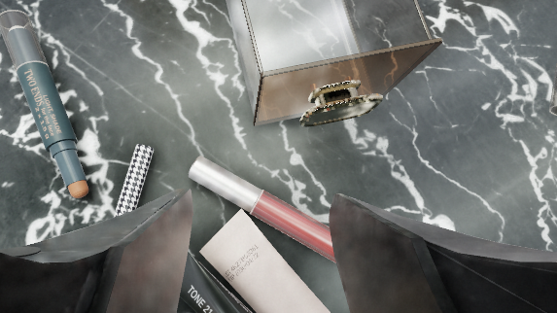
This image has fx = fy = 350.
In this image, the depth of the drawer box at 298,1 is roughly 225 mm.
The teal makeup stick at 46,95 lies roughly 143 mm from the fingertips.
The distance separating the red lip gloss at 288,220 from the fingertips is 67 mm.
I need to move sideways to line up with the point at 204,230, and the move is 28 mm to the left.
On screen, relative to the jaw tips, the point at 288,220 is lower.
